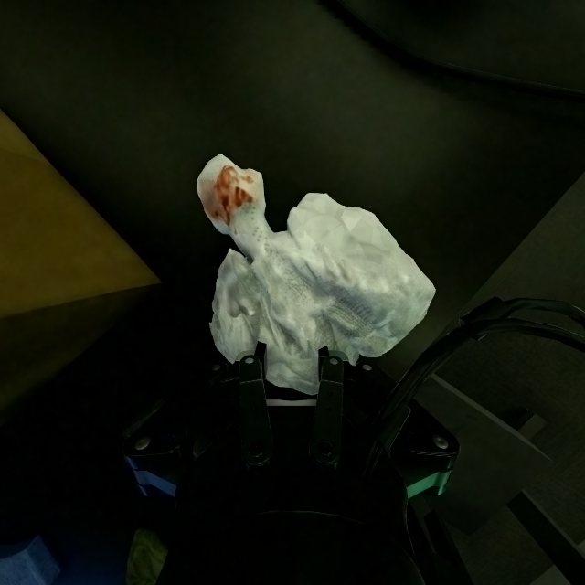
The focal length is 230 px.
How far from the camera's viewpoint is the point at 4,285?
4.60 inches

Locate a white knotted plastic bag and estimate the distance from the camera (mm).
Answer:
(288, 284), 148 mm

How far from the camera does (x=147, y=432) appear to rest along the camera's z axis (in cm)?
9.9

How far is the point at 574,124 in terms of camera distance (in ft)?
0.689

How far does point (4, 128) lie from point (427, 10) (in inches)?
14.35

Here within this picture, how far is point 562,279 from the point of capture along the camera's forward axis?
970 millimetres

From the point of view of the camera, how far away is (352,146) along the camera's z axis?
214 millimetres

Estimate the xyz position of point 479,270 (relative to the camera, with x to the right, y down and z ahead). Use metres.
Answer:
(0.188, -0.023, 0.236)

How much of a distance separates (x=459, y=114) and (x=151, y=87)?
27.4cm

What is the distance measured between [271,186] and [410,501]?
56.8 centimetres

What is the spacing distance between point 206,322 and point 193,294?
0.104ft

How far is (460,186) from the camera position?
0.724 feet

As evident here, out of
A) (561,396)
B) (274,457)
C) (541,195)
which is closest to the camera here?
(274,457)

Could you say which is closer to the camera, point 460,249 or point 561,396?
point 460,249

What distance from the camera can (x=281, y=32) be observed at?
197 mm

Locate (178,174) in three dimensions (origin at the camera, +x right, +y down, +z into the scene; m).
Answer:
(-0.107, -0.111, 0.220)

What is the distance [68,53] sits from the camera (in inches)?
7.92

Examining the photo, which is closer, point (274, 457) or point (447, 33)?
point (274, 457)
